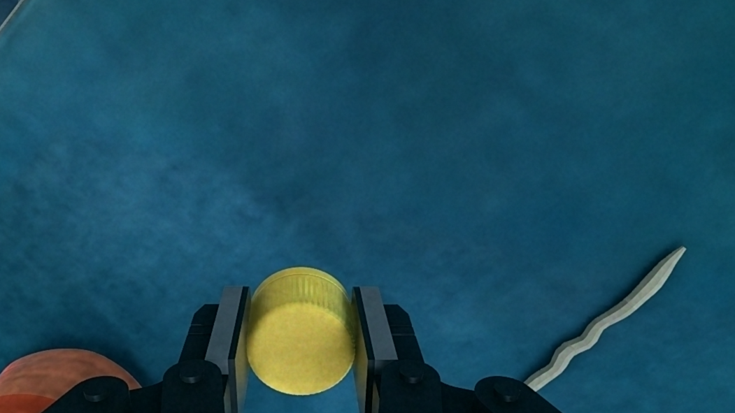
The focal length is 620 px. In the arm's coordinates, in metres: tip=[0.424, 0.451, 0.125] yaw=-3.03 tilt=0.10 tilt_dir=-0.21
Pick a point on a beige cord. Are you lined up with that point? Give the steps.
Beige cord: at (654, 279)
Where the gripper would land: (315, 249)
Offset right in the image: about 0.112 m
Offset up in the image: about -0.005 m
Image right, in the arm's axes = (cos(yaw), sin(yaw)) = (cos(-3.03), sin(-3.03)) = (-0.994, -0.111)
Image up, in the arm's axes = (-sin(yaw), cos(yaw)) = (0.111, -0.994)
Move = offset right * image right + offset up * image up = 0.112 * (-0.994, -0.111) + (-0.005) * (0.111, -0.994) = (-0.112, -0.007) m
Goal = tip + move = (0.424, 0.451) + (-0.112, -0.007) = (0.312, 0.444) m
Distance to move = sqrt((-0.112)^2 + (-0.007)^2) = 0.112 m
Lined up (within 0.02 m)? 0.112 >= 0.02, so no
